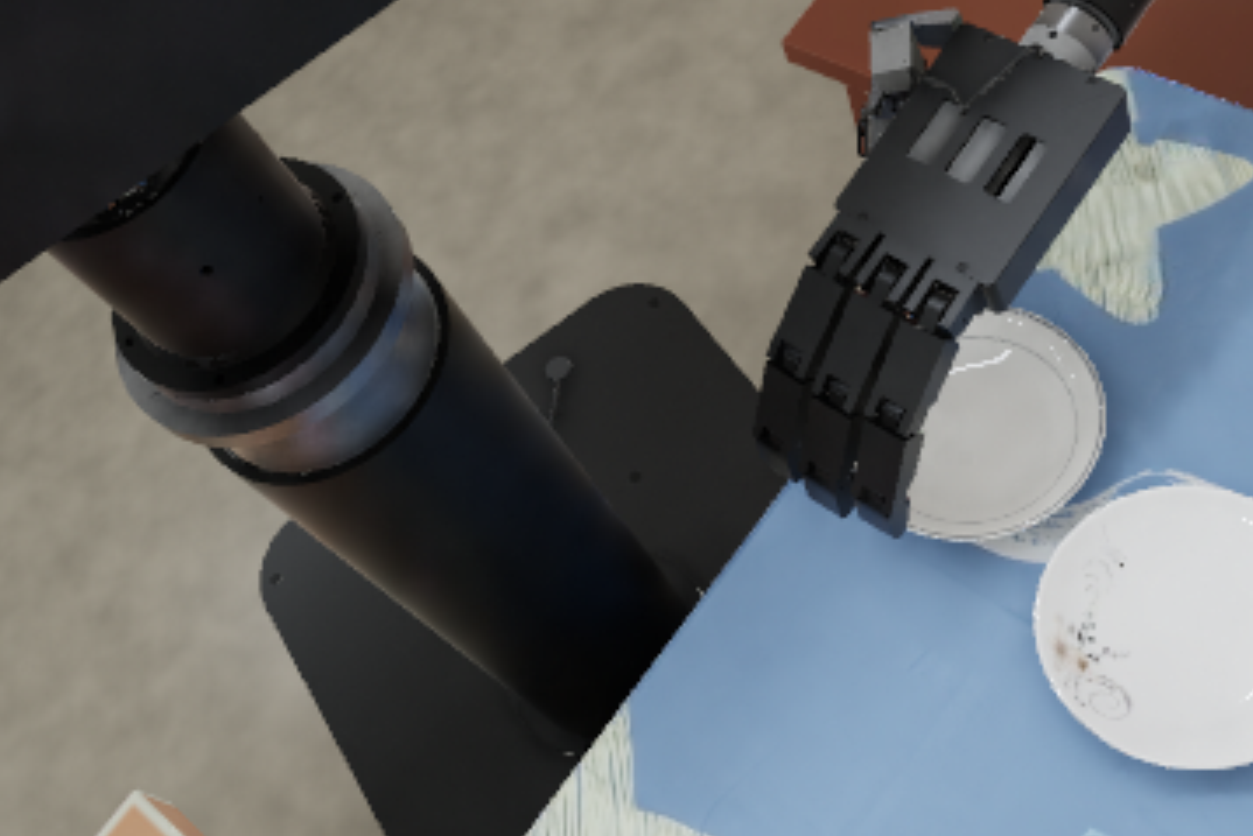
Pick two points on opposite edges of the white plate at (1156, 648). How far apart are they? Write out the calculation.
Real size ≈ 17.1 cm
Edges: (1191, 487), (1191, 768)
Size in pixels = 768 - 487 = 281 px
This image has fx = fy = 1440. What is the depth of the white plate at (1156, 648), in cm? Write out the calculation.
Distance = focal length × real size / size in pixels = 1440 × 17.1 / 281 = 87.6 cm
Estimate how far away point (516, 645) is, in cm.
107.3
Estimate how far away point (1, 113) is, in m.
0.548
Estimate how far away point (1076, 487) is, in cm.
89.3
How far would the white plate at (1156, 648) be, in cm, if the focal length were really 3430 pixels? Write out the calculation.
Distance = focal length × real size / size in pixels = 3430 × 17.1 / 281 = 208.7 cm
